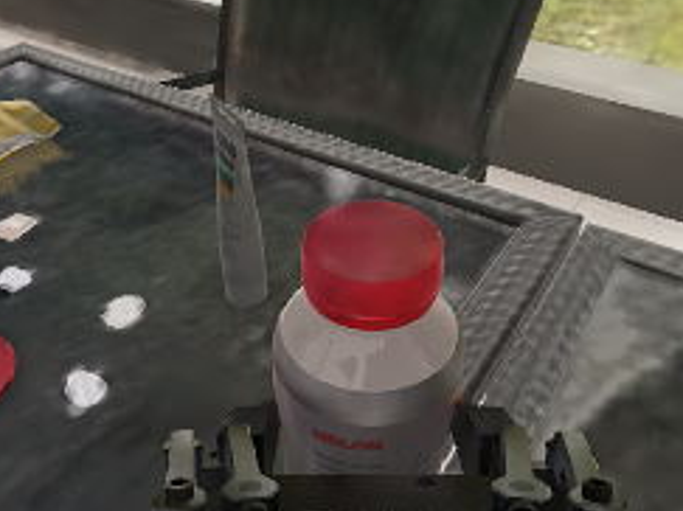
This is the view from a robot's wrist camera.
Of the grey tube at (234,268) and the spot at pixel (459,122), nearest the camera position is the grey tube at (234,268).
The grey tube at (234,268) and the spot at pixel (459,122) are 47 cm apart.
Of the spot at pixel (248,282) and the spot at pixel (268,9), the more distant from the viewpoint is the spot at pixel (268,9).
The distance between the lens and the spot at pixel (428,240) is 17 cm.
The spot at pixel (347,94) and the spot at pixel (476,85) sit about 21 cm from each other.
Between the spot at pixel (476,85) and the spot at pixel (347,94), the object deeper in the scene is the spot at pixel (347,94).
